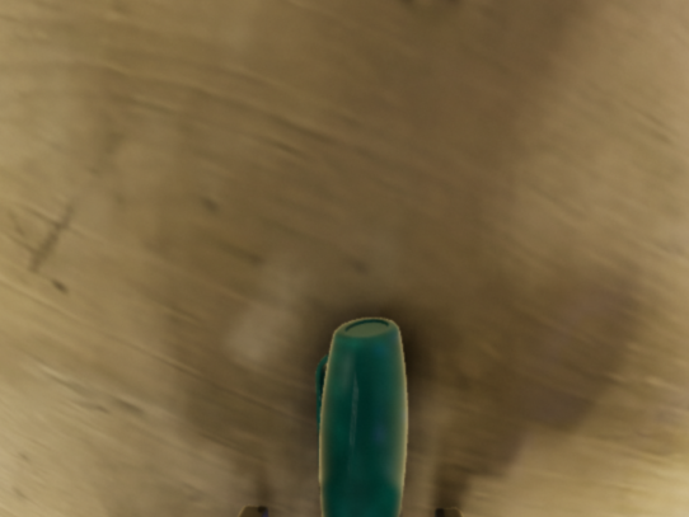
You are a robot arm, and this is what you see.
As far as I can tell, the surface at 134,449 is 0.134 m from the camera.
As far as I can tell, the surface at 352,229 is 0.116 m from the camera.
As far as I can tell, the surface at 169,18 is 0.106 m from the camera.
As far as I can tell, the surface at 248,341 is 0.124 m from the camera.
As far as I can tell, the surface at 235,118 is 0.111 m from the camera.
As far as I can tell, the surface at 159,426 is 0.131 m from the camera.
